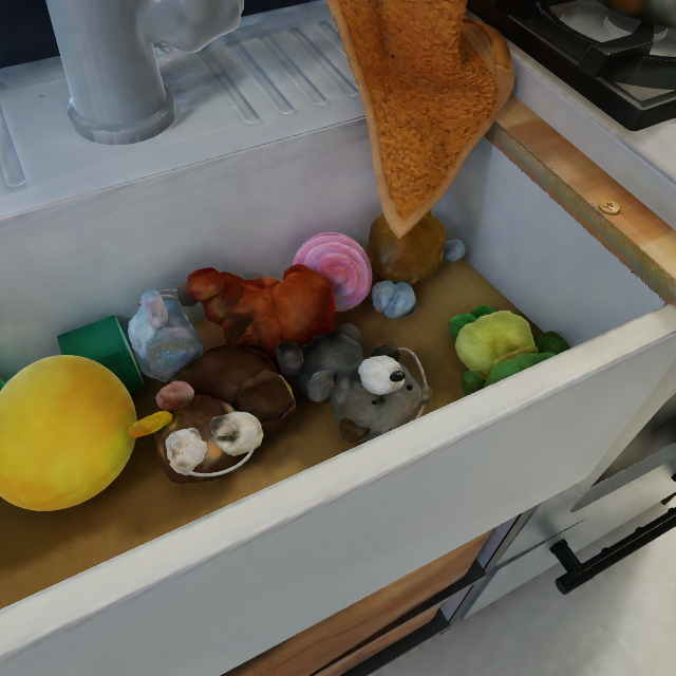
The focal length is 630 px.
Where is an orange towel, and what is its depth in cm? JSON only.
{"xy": [397, 47], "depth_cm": 30.3}
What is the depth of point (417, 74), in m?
0.308
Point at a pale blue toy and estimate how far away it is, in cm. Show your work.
Pixel: (167, 337)
Endpoints: (141, 295), (178, 370)
Size in the image = sqrt((178 - 141)**2 + (370 - 295)**2) = 84 px
Physical size ~ 3.8 cm
Distance from the camera = focal length * physical size / size in the image = 630 * 3.8 / 84 = 28.5 cm
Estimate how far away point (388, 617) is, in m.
0.480
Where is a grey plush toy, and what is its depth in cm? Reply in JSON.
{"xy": [344, 377], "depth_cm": 28.0}
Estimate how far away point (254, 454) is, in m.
0.293
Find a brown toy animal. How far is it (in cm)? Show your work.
Pixel: (219, 421)
Endpoints: (160, 461), (272, 362)
Size in the image = sqrt((272 - 160)**2 + (461 - 362)**2) = 149 px
Physical size ~ 6.7 cm
Distance from the camera = focal length * physical size / size in the image = 630 * 6.7 / 149 = 28.3 cm
